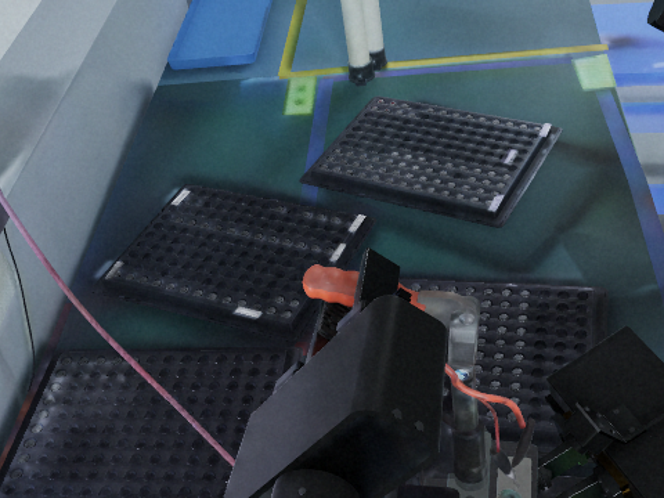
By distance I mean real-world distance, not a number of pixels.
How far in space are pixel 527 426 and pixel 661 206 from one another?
5.094ft

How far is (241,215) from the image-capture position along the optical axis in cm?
116.9

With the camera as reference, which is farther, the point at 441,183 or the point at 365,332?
the point at 441,183

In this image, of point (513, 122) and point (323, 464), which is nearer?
point (323, 464)

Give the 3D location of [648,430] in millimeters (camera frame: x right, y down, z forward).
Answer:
(217, 125, 640)

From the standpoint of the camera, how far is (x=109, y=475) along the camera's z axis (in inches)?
35.21

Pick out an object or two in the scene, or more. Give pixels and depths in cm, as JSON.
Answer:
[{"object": "tray", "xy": [425, 148], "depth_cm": 122.2}]

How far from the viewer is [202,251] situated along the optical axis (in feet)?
3.693

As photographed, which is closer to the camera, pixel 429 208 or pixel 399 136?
pixel 429 208

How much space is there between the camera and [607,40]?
6.447 ft

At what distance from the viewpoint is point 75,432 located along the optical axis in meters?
0.935

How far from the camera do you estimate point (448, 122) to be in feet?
4.162

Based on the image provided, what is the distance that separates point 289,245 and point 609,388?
0.516 metres

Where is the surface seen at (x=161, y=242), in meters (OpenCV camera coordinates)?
(-0.210, -0.008, 1.149)

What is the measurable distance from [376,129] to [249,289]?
33.4 cm

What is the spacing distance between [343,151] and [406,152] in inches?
3.35

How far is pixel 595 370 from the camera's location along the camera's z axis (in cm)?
68.7

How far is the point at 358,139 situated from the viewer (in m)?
1.266
